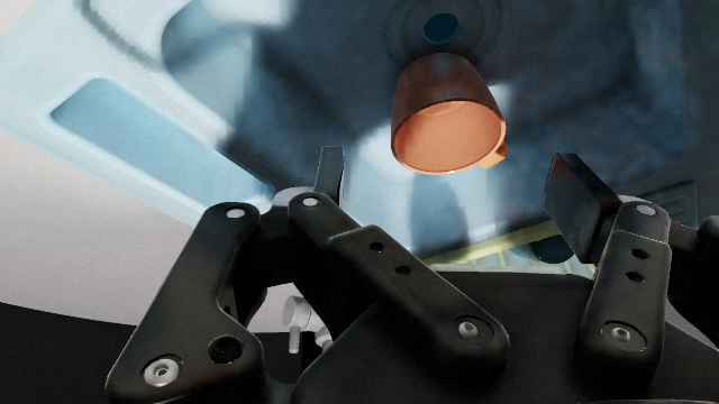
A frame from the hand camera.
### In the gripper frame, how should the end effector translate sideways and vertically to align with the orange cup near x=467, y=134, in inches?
right 1.2 in, down 1.0 in

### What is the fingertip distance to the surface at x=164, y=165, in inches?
5.6 in

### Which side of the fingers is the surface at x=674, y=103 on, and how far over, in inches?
right 4.6 in

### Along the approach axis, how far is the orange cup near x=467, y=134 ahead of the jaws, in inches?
3.5 in

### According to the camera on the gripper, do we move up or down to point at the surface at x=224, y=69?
up

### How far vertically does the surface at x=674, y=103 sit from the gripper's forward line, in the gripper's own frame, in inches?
up 0.2 in

